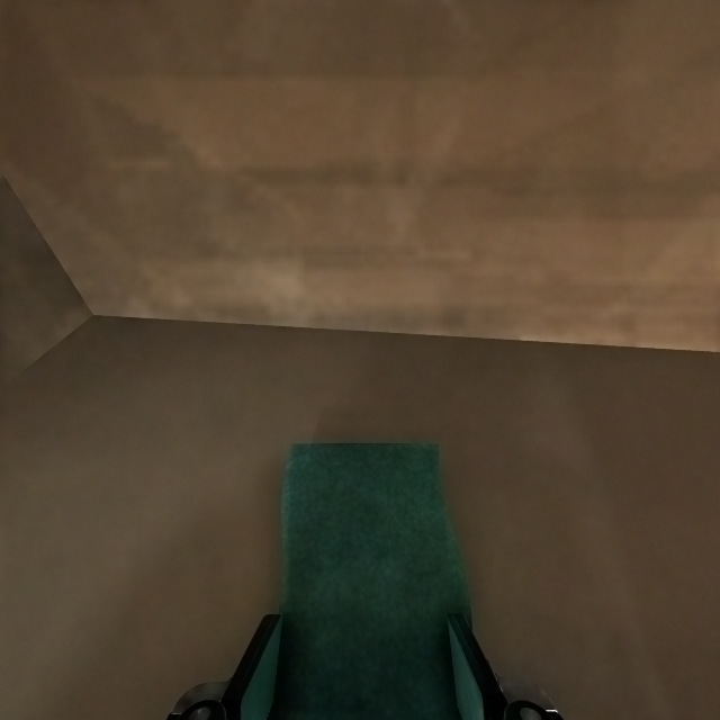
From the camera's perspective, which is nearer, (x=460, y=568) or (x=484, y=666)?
(x=484, y=666)

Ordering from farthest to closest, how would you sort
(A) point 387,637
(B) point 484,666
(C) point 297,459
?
(C) point 297,459, (A) point 387,637, (B) point 484,666

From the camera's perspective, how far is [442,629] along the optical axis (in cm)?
11.6

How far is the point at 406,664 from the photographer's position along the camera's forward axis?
11.1 cm

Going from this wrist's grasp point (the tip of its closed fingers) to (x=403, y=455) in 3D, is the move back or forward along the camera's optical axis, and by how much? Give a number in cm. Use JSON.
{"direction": "forward", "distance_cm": 2.6}

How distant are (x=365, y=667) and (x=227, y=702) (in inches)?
1.89

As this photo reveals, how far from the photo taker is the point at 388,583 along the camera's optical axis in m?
0.124

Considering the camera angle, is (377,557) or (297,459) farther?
(297,459)

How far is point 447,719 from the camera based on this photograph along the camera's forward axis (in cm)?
10.4

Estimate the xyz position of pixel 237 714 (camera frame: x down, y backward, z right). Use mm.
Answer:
(90, -83, -31)

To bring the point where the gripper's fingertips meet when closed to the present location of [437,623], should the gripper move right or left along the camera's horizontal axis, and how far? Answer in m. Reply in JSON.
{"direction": "right", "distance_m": 0.026}

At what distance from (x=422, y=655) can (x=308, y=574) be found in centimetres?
4.8

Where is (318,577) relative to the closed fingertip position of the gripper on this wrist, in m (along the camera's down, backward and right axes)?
(-0.021, -0.001, -0.017)

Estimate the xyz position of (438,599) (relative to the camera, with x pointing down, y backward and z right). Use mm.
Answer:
(89, -121, 29)

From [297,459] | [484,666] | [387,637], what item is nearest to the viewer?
[484,666]

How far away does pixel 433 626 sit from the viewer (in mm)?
117

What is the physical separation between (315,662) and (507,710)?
0.210 ft

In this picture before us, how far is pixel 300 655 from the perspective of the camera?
0.113 m

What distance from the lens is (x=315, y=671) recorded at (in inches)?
4.36

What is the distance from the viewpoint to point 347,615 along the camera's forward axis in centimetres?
11.9

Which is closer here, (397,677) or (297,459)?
(397,677)

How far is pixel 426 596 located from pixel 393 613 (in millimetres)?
14

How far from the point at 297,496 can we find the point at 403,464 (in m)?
0.049

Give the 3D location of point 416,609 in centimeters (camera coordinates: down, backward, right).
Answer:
(9.1, -11.9, 2.1)

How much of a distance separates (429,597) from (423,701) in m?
0.028

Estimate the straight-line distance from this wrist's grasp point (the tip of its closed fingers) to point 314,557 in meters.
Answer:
0.033

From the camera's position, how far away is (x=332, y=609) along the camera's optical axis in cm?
12.0
